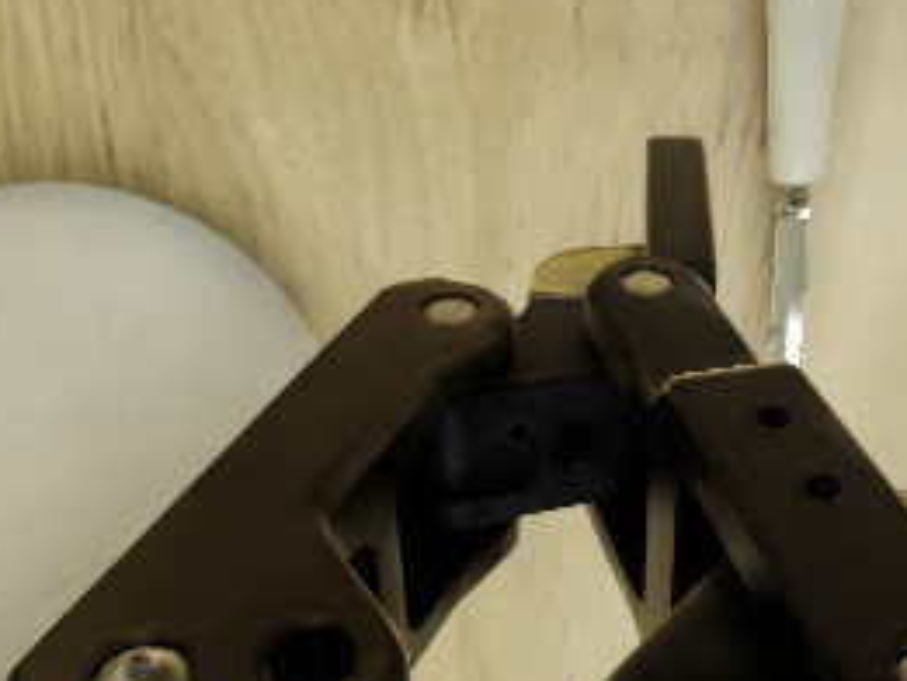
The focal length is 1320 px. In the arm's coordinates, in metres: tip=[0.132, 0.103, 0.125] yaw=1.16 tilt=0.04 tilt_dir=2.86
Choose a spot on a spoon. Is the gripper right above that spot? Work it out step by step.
Spoon: at (801, 64)
Where the gripper would land: (828, 104)
Gap right in the image ≈ -0.007 m
Gap up in the image ≈ 0.010 m
Image right, in the arm's axes = (cos(yaw), sin(yaw)) = (cos(1.16), sin(1.16)) = (0.399, 0.917)
Image up, in the arm's axes = (-sin(yaw), cos(yaw)) = (-0.917, 0.399)
Move = gap right × image right + gap up × image up = -0.007 × (0.399, 0.917) + 0.010 × (-0.917, 0.399) = (-0.012, -0.002) m
Target = tip + move = (0.132, 0.103) + (-0.012, -0.002) = (0.120, 0.101) m
Length of the move = √((-0.012)² + (-0.002)²) = 0.012 m
Lined up (within 0.02 m)? 0.012 < 0.02, so yes
